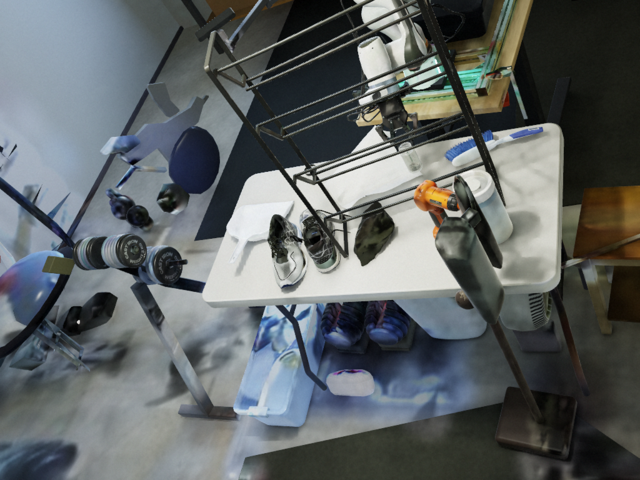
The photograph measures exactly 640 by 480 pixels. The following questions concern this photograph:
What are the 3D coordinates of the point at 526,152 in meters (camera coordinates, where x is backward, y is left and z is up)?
(-1.973, -0.647, 0.273)

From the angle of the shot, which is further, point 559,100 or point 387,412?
point 559,100

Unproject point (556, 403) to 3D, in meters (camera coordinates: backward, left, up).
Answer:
(-2.261, -0.849, -0.587)

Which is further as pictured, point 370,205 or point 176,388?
point 176,388

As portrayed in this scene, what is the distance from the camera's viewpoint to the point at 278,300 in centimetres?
210.1

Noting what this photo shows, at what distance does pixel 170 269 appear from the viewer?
100.61 inches

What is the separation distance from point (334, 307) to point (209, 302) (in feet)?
2.428

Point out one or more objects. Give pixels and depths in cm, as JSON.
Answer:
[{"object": "black wire rack", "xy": [455, 77], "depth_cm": 173.4}, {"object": "running shoe", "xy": [295, 266], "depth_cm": 206.8}, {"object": "small clear jar", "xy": [408, 155], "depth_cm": 199.2}]

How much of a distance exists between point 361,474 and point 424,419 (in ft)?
1.086

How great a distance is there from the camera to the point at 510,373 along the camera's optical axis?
8.135ft

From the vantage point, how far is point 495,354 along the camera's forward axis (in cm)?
255.9

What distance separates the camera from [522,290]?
67.77 inches

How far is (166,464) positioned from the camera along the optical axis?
2.989 meters

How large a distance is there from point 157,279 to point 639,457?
184.9 centimetres

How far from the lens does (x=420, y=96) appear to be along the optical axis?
2.498 metres

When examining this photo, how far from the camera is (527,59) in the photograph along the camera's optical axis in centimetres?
267.4

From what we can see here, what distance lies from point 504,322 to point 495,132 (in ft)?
2.199

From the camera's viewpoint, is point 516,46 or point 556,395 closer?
point 556,395
